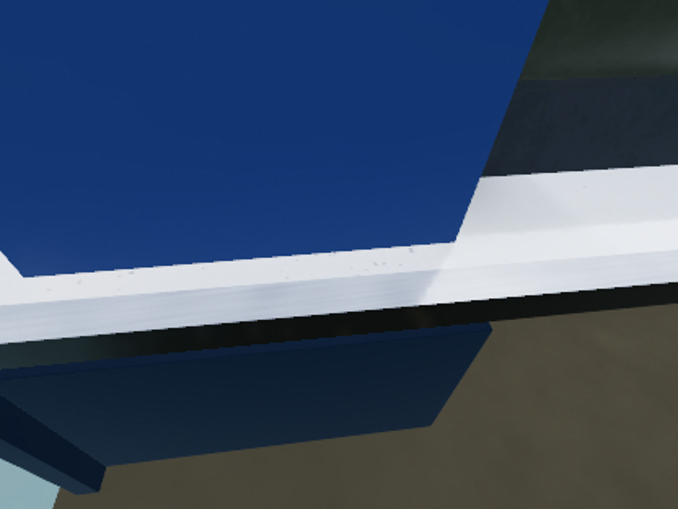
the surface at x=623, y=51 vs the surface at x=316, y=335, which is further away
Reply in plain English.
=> The farther one is the surface at x=623, y=51.
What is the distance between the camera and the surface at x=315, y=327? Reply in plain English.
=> 9.4 in or so.
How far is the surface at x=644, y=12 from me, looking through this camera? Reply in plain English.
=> Around 11.1 in.
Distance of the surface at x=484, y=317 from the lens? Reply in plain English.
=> Its depth is about 10.4 in.
